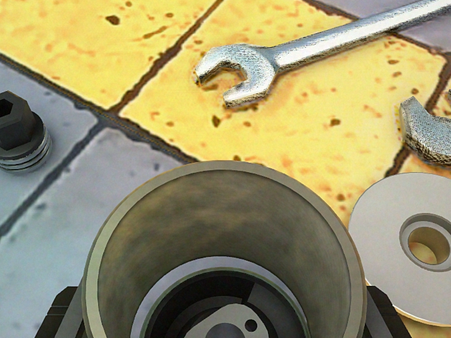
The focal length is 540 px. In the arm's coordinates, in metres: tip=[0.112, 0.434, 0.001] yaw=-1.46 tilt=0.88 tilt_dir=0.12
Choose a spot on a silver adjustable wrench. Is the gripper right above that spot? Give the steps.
Silver adjustable wrench: at (429, 143)
Spot straight below the gripper: (220, 317)
Gap right in the image ~ 0.114 m
Gap up in the image ~ 0.107 m
Image right, in the arm's axes = (cos(yaw), sin(yaw)) = (cos(-1.46), sin(-1.46)) = (0.111, -0.994)
Image up, in the arm's axes = (-sin(yaw), cos(yaw)) = (0.994, 0.111)
Move = gap right * image right + gap up * image up = 0.114 * (0.111, -0.994) + 0.107 * (0.994, 0.111) = (0.119, -0.101) m
New position = tip + move = (0.112, 0.434) + (0.119, -0.101) = (0.231, 0.333) m
Distance to move = sqrt(0.119**2 + (-0.101)**2) = 0.156 m
Lined up (within 0.02 m)? 0.156 >= 0.02, so no
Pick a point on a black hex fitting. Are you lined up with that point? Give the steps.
Black hex fitting: at (9, 134)
Spot straight below the gripper: (220, 317)
Gap right in the image ~ -0.103 m
Gap up in the image ~ 0.102 m
Image right, in the arm's axes = (cos(yaw), sin(yaw)) = (cos(-1.46), sin(-1.46)) = (0.111, -0.994)
Image up, in the arm's axes = (-sin(yaw), cos(yaw)) = (0.994, 0.111)
Move = gap right * image right + gap up * image up = -0.103 * (0.111, -0.994) + 0.102 * (0.994, 0.111) = (0.090, 0.114) m
New position = tip + move = (0.112, 0.434) + (0.090, 0.114) = (0.202, 0.548) m
Distance to move = sqrt(0.090**2 + 0.114**2) = 0.145 m
Lined up (within 0.02 m)? 0.145 >= 0.02, so no
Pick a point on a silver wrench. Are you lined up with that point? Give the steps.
Silver wrench: at (245, 54)
Spot straight below the gripper: (220, 317)
Gap right in the image ~ 0.019 m
Gap up in the image ~ 0.177 m
Image right, in the arm's axes = (cos(yaw), sin(yaw)) = (cos(-1.46), sin(-1.46)) = (0.111, -0.994)
Image up, in the arm's axes = (-sin(yaw), cos(yaw)) = (0.994, 0.111)
Move = gap right * image right + gap up * image up = 0.019 * (0.111, -0.994) + 0.177 * (0.994, 0.111) = (0.178, 0.001) m
New position = tip + move = (0.112, 0.434) + (0.178, 0.001) = (0.290, 0.435) m
Distance to move = sqrt(0.178**2 + 0.001**2) = 0.178 m
Lined up (within 0.02 m)? 0.178 >= 0.02, so no
